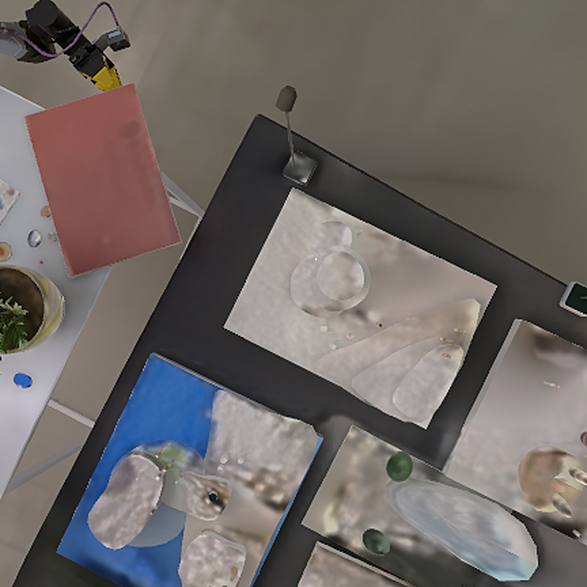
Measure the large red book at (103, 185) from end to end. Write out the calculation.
True size: about 37.3 cm
Opposite edges: (77, 100), (126, 260)
Apparent size = sqrt((126 - 77)^2 + (260 - 100)^2) = 167 px
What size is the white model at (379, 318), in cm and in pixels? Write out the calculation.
True size: about 47.5 cm
Opposite edges: (257, 258), (463, 360)
Apparent size = sqrt((463 - 257)^2 + (360 - 258)^2) = 230 px
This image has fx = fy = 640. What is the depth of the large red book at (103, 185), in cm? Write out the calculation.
Distance from the camera = focal length * true size / apparent size = 640 * 37.3 / 167 = 142.9 cm
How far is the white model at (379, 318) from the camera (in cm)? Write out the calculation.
Distance from the camera = focal length * true size / apparent size = 640 * 47.5 / 230 = 132.2 cm
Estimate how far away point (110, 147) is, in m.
1.405
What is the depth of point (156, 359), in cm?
139.9
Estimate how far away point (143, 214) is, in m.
1.398
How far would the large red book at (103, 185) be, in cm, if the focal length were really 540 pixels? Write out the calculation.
Distance from the camera = focal length * true size / apparent size = 540 * 37.3 / 167 = 120.6 cm
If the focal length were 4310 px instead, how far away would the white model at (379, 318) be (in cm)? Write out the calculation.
Distance from the camera = focal length * true size / apparent size = 4310 * 47.5 / 230 = 890.1 cm
